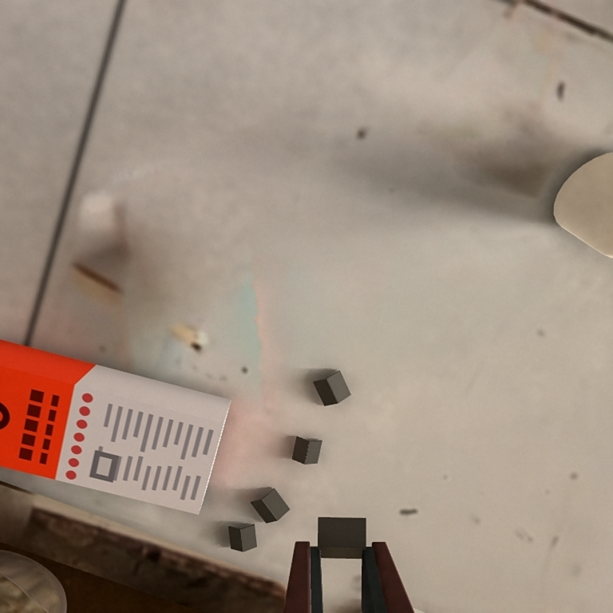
- Distance from camera to point x=378, y=595: does it exceed 30cm?
= No.
- Distance from camera to the small dark grey fastener at x=343, y=532: does it exceed 30cm?
= No.
- Distance from camera to point x=31, y=446: does it exceed 10cm?
= Yes.
- Distance from camera to point x=168, y=568: does it exceed 18cm?
= Yes.
